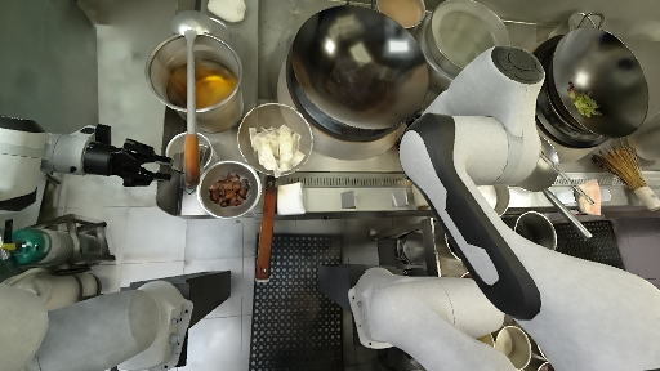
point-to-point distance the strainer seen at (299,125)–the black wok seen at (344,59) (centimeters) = 28.3
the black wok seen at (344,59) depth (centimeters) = 99.8
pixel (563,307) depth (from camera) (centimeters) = 23.9
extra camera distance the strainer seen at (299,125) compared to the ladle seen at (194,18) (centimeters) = 21.2
